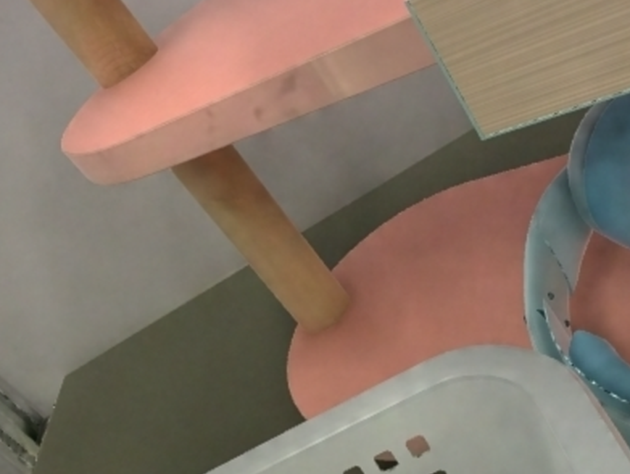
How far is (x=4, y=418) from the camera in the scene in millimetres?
610

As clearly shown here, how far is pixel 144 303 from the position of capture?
2.001 feet

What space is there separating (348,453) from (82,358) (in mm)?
445

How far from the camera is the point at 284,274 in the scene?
399 millimetres

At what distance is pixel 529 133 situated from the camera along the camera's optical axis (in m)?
0.503

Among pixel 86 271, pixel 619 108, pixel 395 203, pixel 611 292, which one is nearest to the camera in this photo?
pixel 619 108

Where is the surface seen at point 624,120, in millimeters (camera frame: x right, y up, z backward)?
(116, 44, -279)

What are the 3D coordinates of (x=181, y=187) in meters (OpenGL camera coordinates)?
(-0.097, 0.036, -0.565)

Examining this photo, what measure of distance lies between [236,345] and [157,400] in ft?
0.210

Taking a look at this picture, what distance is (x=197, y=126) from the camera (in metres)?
0.240

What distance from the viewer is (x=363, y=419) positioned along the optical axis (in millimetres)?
227

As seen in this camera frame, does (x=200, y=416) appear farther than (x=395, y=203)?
No

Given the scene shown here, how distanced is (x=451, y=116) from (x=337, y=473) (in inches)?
14.58

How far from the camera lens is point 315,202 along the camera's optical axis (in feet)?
1.901

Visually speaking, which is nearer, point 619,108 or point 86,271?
point 619,108

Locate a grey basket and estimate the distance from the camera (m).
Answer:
(538,452), 0.208 m

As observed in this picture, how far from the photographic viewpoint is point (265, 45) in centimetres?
24.8

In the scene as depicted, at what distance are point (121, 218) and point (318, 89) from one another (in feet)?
1.270
